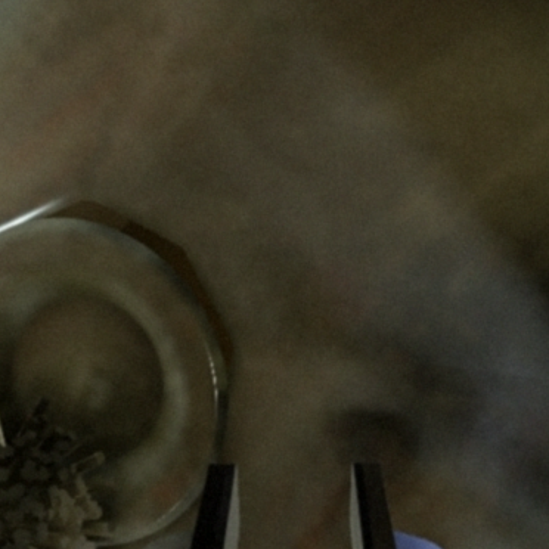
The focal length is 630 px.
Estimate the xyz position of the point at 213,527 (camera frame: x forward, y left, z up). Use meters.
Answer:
(0.141, 0.014, -0.057)

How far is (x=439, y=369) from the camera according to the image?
0.181m

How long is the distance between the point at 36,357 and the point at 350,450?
117 mm

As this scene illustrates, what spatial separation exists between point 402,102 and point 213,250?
0.232 feet

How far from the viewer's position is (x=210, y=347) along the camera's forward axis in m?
0.197

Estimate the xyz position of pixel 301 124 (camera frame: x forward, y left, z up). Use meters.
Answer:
(0.182, -0.008, 0.043)

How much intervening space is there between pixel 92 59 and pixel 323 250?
93 millimetres

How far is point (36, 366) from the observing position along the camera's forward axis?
0.750ft

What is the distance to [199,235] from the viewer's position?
0.196 m

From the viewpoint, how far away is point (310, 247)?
0.187 meters

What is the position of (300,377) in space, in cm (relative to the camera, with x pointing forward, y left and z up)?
(19.3, -0.8, -3.2)

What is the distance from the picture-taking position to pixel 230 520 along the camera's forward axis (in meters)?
0.150

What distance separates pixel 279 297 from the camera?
0.628 feet

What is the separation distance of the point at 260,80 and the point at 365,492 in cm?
11.7

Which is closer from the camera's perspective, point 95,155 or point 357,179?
point 357,179

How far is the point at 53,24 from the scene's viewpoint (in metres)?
0.198

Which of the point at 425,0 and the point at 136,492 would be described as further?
the point at 136,492

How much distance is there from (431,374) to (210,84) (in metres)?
0.107

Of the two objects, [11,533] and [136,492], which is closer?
[11,533]

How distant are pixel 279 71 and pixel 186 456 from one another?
0.122 metres

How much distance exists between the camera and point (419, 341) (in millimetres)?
182
